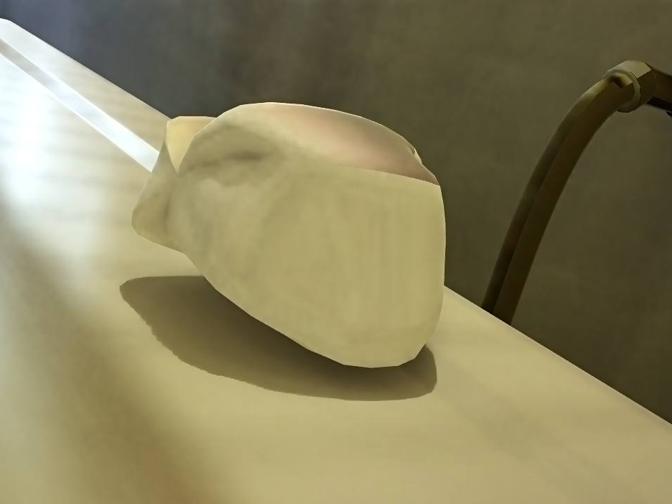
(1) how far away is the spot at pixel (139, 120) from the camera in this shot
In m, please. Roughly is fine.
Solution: 0.33
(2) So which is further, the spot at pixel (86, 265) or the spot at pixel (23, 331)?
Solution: spot at pixel (86, 265)
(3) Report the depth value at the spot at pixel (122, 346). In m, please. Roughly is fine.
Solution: 0.14
